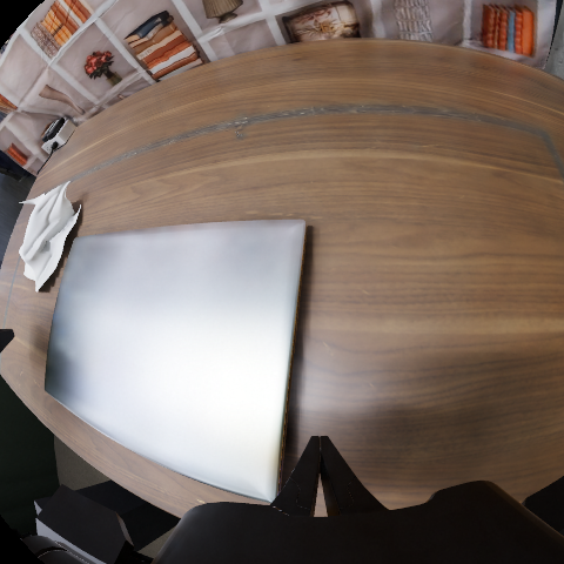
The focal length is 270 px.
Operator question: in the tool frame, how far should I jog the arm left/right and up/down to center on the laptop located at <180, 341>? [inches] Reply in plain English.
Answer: To line the gripper up with the laptop located at <180, 341> in its own frame, it should move 4.5 in left and 0.6 in up.
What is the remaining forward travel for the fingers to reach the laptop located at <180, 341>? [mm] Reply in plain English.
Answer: Depth-wise, along the approach, the laptop located at <180, 341> lies in front of the fingers by 89 mm.
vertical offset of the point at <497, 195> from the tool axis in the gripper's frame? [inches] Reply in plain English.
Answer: The TCP, moving up or down in the end effector's frame to center on the point at <497, 195>, needs to go 5.8 in up.
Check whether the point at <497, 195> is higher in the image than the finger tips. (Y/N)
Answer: Y.
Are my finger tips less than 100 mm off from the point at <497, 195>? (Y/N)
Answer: N.
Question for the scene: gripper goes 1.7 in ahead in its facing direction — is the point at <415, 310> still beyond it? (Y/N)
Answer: Y.
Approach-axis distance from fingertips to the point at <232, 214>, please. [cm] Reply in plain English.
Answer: Measured along the approach axis, the fingertips are short of the point at <232, 214> by 16.4 cm.
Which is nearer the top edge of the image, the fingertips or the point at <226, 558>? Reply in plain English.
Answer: The fingertips are closer to the top edge than the point at <226, 558>.
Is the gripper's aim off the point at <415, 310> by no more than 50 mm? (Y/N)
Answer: N.
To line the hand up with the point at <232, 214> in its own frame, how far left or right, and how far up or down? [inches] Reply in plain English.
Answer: The alignment correction needed for the point at <232, 214> in the gripper's own frame is 3.2 in left and 4.7 in up.
